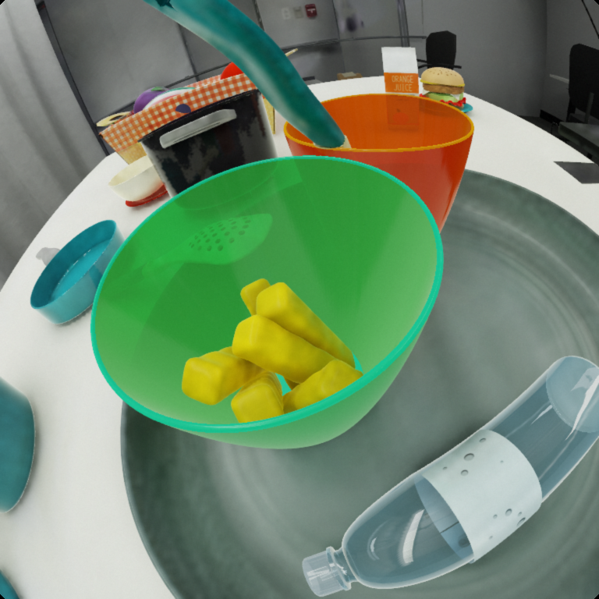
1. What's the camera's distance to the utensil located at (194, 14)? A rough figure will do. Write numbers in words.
three centimetres
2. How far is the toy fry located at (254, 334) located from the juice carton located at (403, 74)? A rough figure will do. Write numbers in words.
thirty-four centimetres
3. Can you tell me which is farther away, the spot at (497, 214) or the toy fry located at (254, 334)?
the spot at (497, 214)
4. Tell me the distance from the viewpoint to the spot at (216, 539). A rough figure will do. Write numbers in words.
eight centimetres
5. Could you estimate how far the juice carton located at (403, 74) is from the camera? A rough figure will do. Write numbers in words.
twenty-four centimetres
